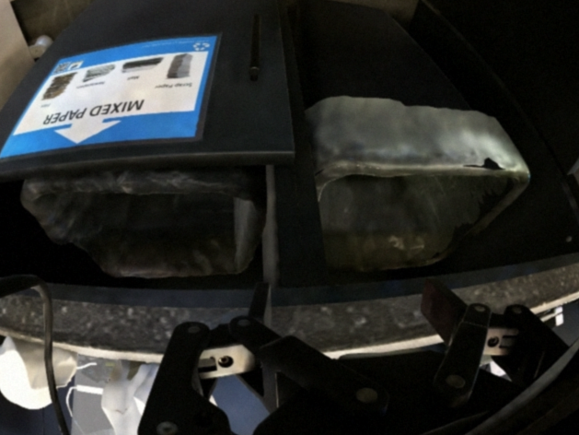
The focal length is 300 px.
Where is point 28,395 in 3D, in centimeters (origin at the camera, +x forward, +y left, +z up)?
(18.5, 27.1, -18.5)

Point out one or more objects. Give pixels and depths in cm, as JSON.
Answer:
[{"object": "bin liner", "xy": [413, 211], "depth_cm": 73.6}]

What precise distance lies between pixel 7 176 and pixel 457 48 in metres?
0.90

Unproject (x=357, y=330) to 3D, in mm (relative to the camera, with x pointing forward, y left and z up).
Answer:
(191, -46, -77)

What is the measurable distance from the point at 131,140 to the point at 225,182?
0.12m

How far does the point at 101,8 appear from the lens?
18.11 inches

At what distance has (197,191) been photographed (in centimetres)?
34.7

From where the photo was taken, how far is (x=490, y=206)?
0.48 m

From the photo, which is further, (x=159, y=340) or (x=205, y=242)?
(x=205, y=242)

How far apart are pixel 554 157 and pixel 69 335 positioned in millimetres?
682

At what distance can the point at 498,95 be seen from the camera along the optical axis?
0.47 meters

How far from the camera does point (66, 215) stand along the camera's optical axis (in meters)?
0.43

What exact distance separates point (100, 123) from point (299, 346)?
32.1cm

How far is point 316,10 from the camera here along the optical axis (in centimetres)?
62.5

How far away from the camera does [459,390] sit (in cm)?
6.1

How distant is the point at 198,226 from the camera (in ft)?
2.34

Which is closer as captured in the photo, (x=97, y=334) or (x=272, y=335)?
(x=272, y=335)

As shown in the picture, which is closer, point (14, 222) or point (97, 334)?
point (97, 334)
